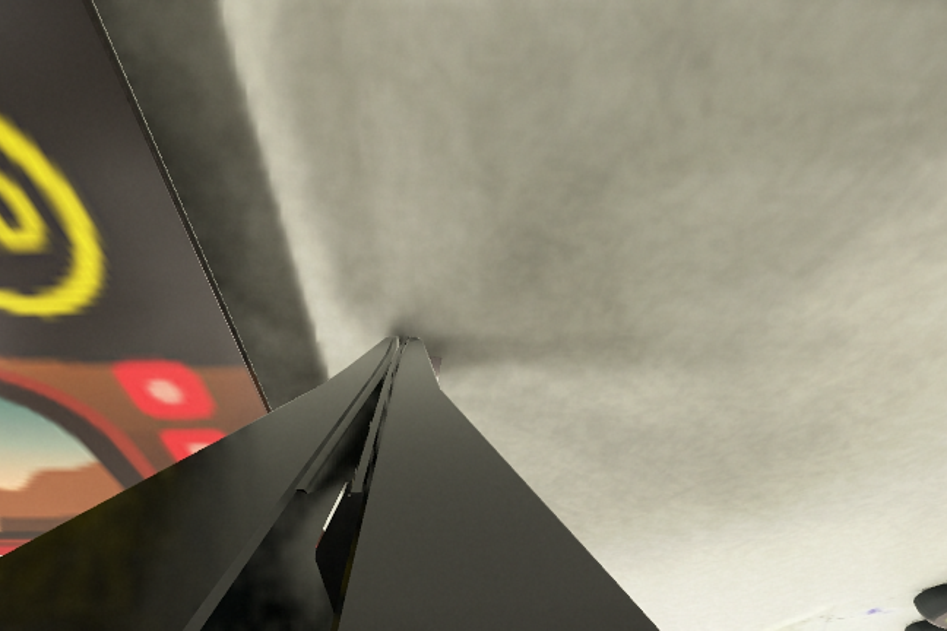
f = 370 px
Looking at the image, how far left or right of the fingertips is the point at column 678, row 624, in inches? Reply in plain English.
The side offset from the fingertips to the point at column 678, row 624 works out to 5.4 in to the right.
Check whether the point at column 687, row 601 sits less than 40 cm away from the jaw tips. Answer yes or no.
Yes
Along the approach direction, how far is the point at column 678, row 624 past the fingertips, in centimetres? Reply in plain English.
Along the gripper's pointing direction, the point at column 678, row 624 lies ahead of the fingertips by 0.7 cm.
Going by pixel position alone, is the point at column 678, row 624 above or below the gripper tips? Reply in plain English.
In the photo, the point at column 678, row 624 is below the gripper tips.
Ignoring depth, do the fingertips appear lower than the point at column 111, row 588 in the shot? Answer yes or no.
No.
